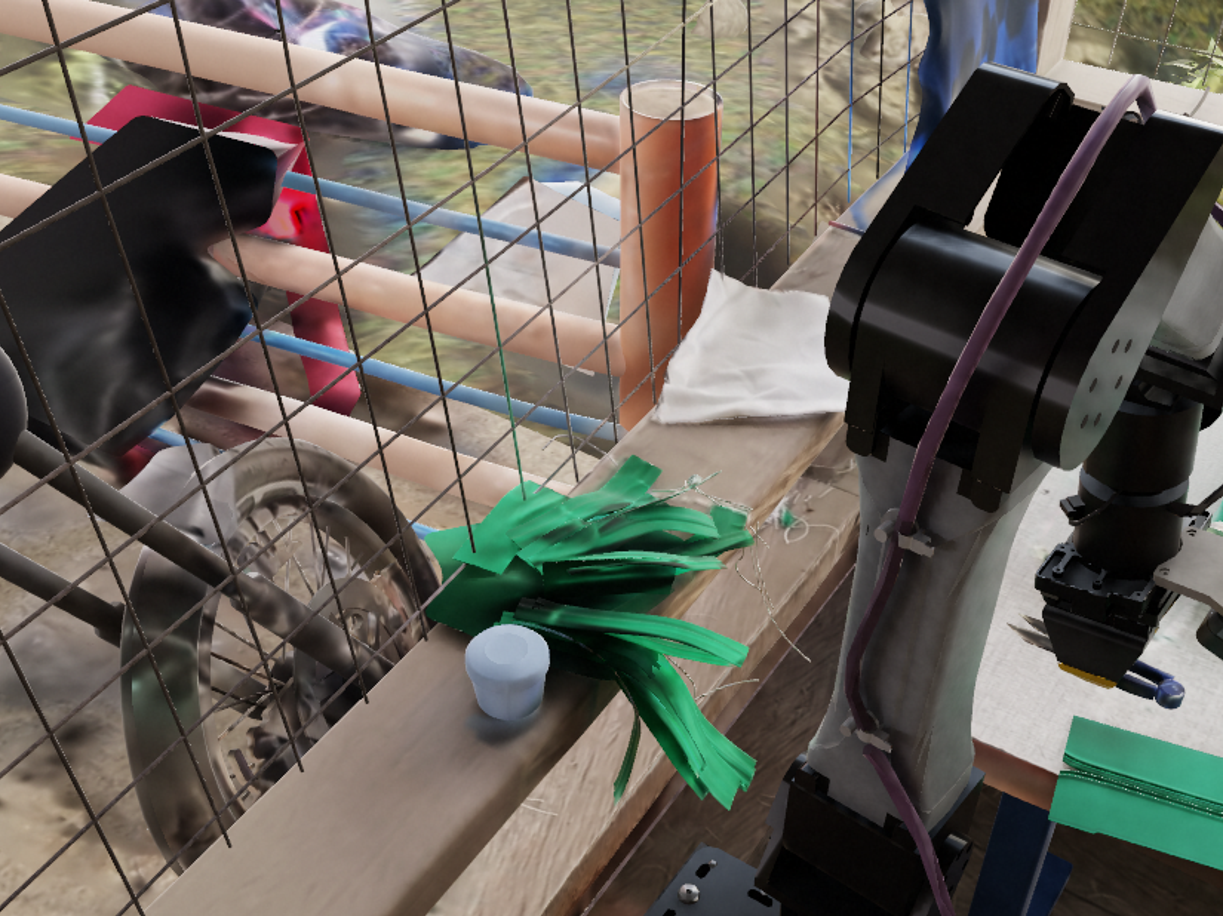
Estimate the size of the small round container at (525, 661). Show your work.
Real size ≈ 5.4 cm
Opposite edges: (507, 624), (507, 719)
Size in pixels = 719 - 624 = 95 px
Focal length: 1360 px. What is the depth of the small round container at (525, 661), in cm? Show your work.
Distance = focal length * real size / size in pixels = 1360 * 5.4 / 95 = 77.3 cm
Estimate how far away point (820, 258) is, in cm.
113.4
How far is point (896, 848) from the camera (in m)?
0.588
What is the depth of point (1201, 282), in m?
0.577
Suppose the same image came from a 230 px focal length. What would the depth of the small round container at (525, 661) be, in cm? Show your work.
Distance = focal length * real size / size in pixels = 230 * 5.4 / 95 = 13.1 cm
